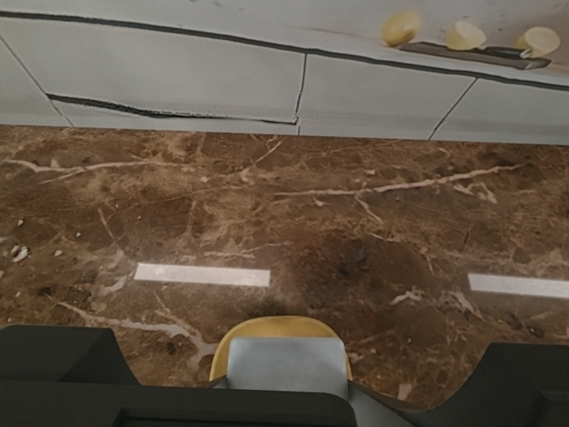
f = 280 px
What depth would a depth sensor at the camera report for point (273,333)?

21.5 cm.

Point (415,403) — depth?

21.2 cm.

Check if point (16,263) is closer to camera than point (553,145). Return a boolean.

True

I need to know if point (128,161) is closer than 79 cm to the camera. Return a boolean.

True

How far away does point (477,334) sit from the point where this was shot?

23.5 cm.

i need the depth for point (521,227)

28.5 cm.

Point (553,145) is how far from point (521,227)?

14.0 cm.

